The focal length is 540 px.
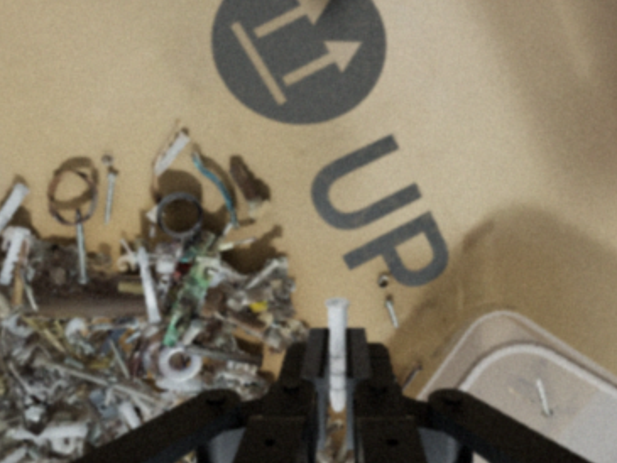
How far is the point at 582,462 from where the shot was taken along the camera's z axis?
0.106 m

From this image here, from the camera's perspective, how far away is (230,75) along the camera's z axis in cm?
27.0

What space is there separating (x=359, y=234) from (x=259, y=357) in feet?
0.292

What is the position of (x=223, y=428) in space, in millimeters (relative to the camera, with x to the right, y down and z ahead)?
(-20, 47, 129)

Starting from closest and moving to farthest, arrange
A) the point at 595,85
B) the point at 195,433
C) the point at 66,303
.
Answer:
1. the point at 195,433
2. the point at 595,85
3. the point at 66,303

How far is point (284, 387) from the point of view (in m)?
0.137

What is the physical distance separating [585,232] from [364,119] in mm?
133

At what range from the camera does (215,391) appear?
136 millimetres

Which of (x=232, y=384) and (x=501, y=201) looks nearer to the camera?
(x=501, y=201)

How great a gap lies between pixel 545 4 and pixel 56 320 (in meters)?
0.302

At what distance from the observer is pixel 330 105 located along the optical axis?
0.270m

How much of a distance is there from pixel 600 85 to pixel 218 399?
0.781 feet

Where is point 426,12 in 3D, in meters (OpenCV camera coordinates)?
(0.057, -0.105, 0.255)

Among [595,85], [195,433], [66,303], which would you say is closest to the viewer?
[195,433]

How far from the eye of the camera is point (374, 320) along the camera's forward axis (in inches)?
11.72

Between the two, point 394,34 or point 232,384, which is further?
point 232,384

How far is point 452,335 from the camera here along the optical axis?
29.6cm

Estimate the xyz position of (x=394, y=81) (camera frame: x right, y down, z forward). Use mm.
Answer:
(43, -74, 265)

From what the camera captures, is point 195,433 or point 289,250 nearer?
point 195,433

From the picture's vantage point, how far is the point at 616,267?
11.11 inches

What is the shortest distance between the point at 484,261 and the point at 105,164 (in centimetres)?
20.4

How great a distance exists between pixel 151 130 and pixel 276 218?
7.7 cm

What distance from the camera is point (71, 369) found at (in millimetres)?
309
